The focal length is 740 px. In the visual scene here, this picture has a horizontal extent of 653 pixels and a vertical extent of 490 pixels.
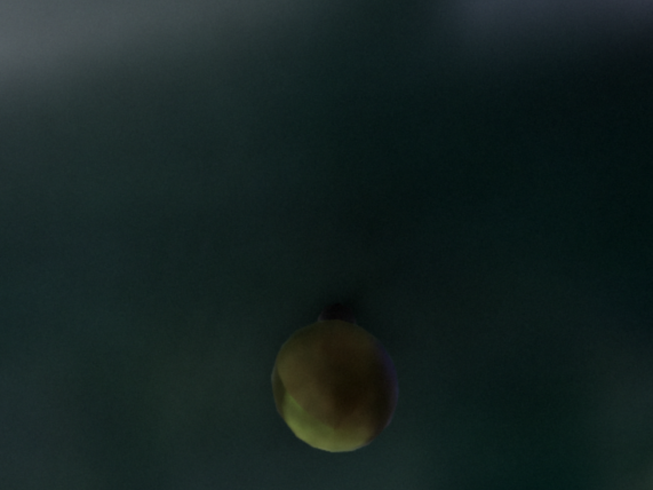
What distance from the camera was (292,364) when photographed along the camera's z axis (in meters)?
0.115

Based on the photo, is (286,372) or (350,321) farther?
(350,321)

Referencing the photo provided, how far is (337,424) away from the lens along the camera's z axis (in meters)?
0.110

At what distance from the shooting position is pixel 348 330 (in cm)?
11.9

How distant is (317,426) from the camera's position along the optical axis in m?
0.111

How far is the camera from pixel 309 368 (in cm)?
11.3

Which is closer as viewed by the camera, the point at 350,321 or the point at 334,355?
the point at 334,355

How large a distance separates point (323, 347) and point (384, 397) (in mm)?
12

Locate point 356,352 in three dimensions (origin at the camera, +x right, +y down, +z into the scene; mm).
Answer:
(5, 17, 115)

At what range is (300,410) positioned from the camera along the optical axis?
112 mm

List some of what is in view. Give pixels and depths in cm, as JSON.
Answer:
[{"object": "small yellow ball", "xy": [344, 364], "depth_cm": 11.2}]

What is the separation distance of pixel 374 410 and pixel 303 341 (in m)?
0.015

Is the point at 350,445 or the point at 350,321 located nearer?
the point at 350,445

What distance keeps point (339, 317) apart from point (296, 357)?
0.071 ft

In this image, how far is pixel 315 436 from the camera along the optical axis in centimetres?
11.2

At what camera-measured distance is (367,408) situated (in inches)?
4.39

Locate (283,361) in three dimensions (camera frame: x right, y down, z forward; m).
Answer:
(-0.007, 0.018, 0.117)
